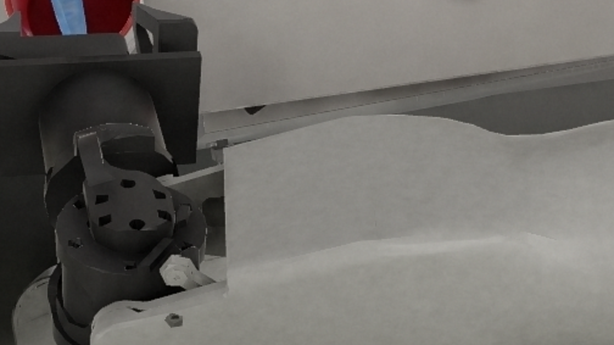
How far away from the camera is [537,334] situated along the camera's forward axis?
0.513 metres

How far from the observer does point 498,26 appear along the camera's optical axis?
2.880 ft

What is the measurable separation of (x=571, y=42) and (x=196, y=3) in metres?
0.265

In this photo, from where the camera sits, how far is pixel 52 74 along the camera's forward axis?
1.981 ft

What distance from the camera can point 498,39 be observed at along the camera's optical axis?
87.8 centimetres

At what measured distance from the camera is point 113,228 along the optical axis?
49.9cm

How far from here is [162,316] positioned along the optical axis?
0.487 metres

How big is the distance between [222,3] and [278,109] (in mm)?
87

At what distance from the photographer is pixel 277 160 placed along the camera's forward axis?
0.528 metres

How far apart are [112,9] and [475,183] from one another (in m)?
0.408

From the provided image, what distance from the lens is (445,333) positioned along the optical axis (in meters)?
0.503

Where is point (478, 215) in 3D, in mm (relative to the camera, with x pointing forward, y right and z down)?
(487, 67, 17)

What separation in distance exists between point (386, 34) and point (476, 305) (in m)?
0.400

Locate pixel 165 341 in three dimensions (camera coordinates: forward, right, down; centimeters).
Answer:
(49.4, -5.6, 6.6)

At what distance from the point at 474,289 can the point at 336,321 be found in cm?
5.5

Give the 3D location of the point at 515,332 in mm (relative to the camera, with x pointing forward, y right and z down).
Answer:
(510, 85, 65)

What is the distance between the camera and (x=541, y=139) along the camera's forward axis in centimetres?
52.8
